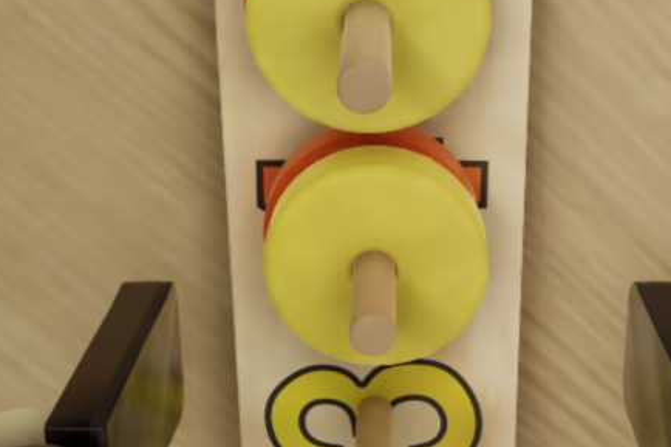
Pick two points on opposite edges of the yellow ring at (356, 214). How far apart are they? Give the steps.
Actual size: about 3.6 cm
Opposite edges: (262, 255), (488, 255)
Size in the image = 488 - 262 = 226 px
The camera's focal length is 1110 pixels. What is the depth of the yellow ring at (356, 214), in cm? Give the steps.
Distance = focal length * actual size / size in the image = 1110 * 3.6 / 226 = 17.7 cm
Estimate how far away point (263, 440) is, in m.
0.216
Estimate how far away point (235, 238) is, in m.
0.202
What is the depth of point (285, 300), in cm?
18.2
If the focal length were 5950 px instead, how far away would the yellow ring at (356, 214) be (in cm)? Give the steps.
Distance = focal length * actual size / size in the image = 5950 * 3.6 / 226 = 94.8 cm
